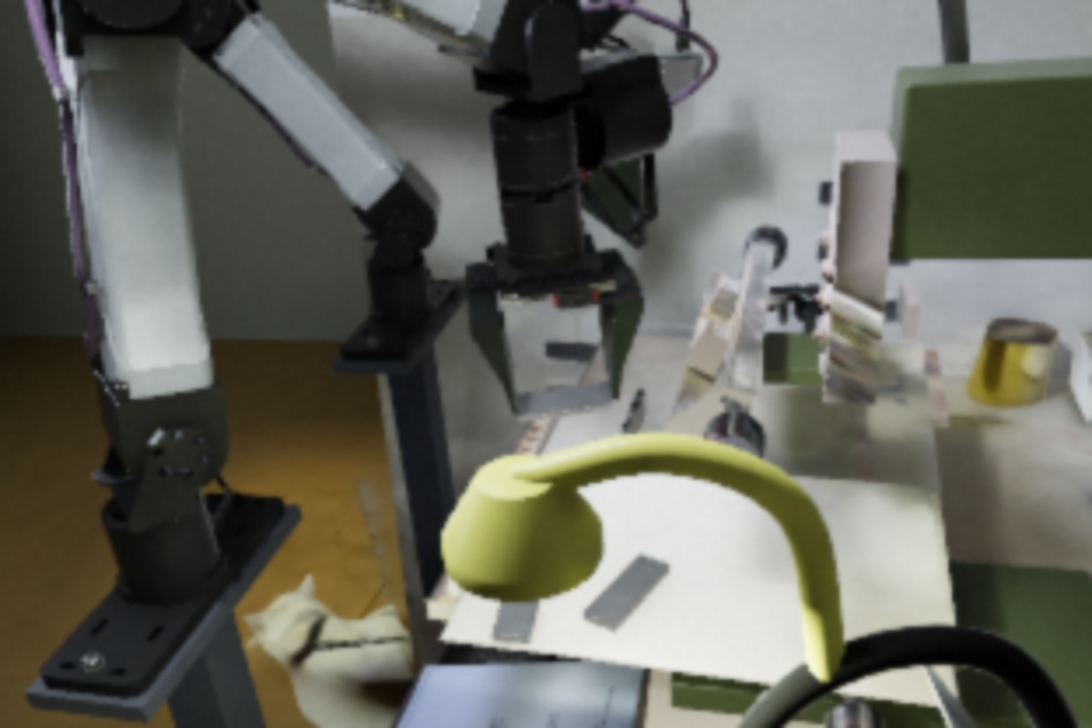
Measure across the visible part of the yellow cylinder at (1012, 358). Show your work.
Real size ≈ 10.1 cm
Edges: (1001, 408), (1022, 318)
Size in pixels = √((1022 − 1001)² + (408 − 318)²) = 92 px
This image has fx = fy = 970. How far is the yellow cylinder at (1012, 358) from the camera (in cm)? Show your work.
Distance from the camera = focal length × real size / size in pixels = 970 × 10.1 / 92 = 106.5 cm
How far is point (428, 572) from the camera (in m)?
1.17
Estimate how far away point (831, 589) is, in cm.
23.5
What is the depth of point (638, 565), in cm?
63.5
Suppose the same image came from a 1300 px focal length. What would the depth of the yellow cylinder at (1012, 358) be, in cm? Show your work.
Distance from the camera = focal length × real size / size in pixels = 1300 × 10.1 / 92 = 142.7 cm
